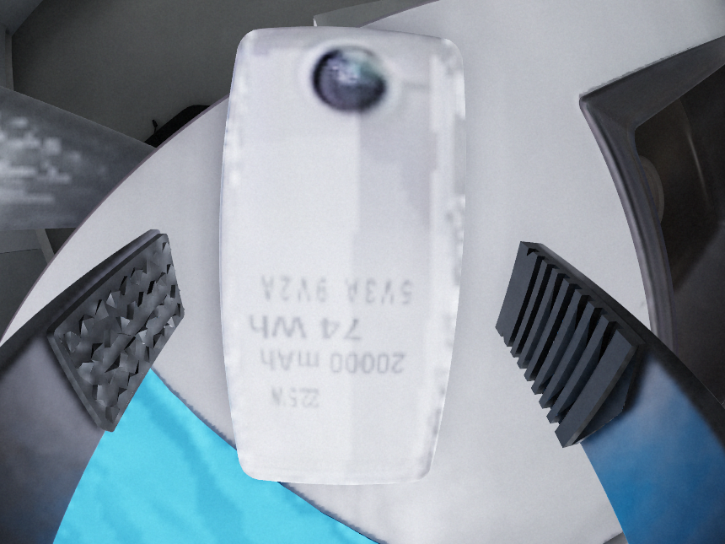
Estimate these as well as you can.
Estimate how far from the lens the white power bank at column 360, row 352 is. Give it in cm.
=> Approximately 8.4 cm.
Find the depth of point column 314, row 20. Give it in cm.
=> Approximately 62.9 cm.
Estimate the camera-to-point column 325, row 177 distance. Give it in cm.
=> Approximately 7.8 cm.
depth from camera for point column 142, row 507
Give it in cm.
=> Approximately 11.4 cm.
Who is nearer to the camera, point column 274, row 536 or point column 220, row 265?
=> Point column 220, row 265.
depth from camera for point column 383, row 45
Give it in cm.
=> Approximately 7.3 cm.
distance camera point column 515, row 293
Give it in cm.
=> Approximately 6.8 cm.
